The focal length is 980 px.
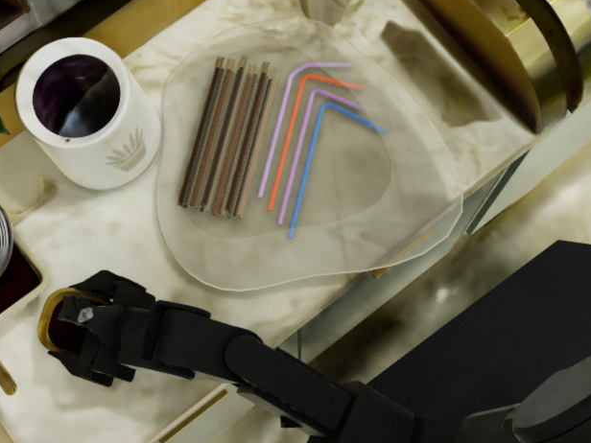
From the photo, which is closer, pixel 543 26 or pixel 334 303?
pixel 543 26

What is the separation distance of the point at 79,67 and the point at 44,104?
0.194 feet

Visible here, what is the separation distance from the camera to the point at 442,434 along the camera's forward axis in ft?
3.563

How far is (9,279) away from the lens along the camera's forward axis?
1139 mm

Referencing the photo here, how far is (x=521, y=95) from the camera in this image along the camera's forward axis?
1201 millimetres

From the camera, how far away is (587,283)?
185.3 centimetres

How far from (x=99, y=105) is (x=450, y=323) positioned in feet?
2.894

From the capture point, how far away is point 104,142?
107.6 cm

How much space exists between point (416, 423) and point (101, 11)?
0.602 m

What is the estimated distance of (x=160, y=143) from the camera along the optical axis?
1.222 m

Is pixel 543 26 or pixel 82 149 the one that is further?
pixel 543 26

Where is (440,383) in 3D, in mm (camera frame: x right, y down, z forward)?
(268, 299, 1807)

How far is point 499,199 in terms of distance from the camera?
1.812m

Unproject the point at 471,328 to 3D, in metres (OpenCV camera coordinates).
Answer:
(0.329, 0.200, 1.833)

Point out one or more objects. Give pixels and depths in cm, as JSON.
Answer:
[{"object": "white cylindrical container", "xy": [106, 114], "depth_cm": 122.2}, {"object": "brown straw", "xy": [213, 174], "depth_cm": 119.8}]

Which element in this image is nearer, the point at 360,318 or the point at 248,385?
the point at 248,385

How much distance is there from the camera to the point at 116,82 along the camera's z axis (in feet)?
3.822

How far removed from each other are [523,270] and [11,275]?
1.052 meters
